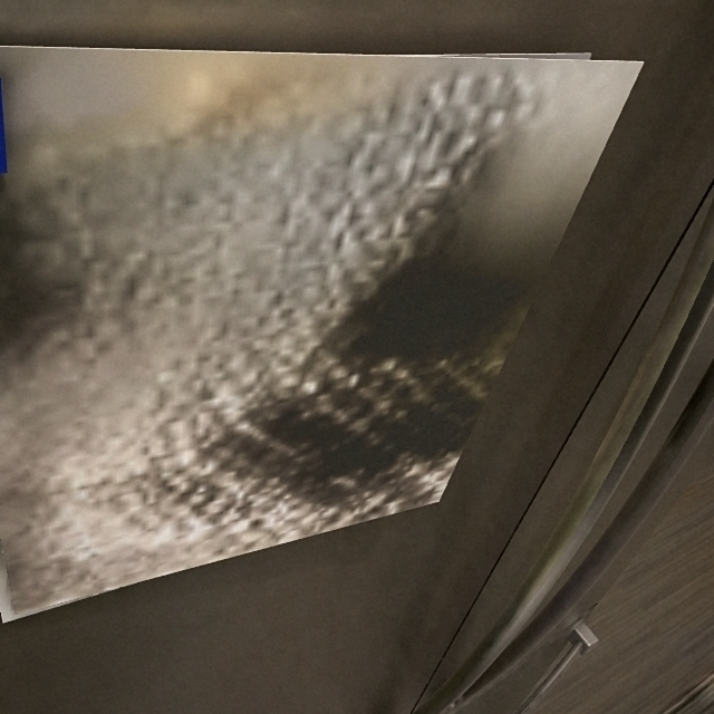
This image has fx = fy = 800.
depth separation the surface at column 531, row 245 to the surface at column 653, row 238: 4.8 inches
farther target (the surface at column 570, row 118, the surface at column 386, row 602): The surface at column 386, row 602
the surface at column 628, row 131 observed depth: 13.8 inches
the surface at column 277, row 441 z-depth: 13.2 inches
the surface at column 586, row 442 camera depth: 23.5 inches
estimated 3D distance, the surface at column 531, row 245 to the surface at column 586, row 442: 12.7 inches
